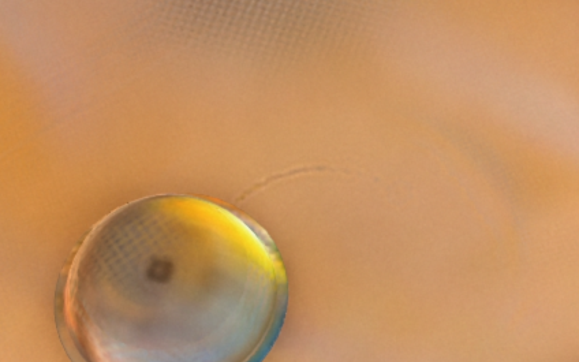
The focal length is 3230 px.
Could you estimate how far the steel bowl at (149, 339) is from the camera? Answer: about 0.762 meters
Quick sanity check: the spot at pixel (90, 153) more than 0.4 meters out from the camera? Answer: yep
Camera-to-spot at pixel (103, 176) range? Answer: about 0.803 meters
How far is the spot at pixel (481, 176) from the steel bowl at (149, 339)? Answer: about 0.094 meters
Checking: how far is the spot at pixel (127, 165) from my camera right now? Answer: about 0.803 meters
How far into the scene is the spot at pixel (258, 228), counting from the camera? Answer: about 0.790 meters
